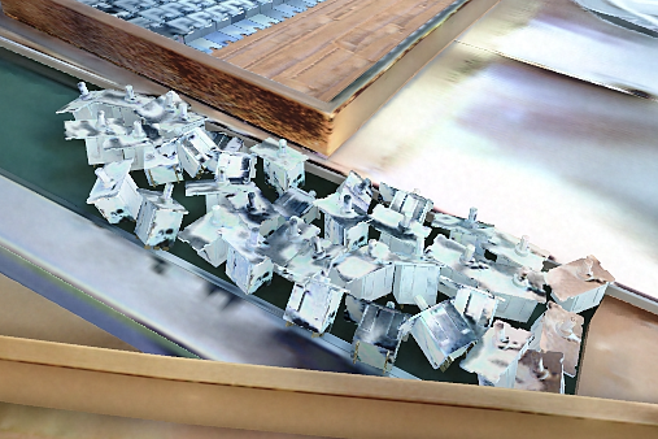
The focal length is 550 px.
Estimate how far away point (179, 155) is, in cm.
43.1
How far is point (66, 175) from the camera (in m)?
0.433
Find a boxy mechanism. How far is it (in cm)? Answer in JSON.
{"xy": [383, 338], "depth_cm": 31.6}
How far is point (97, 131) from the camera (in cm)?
41.9
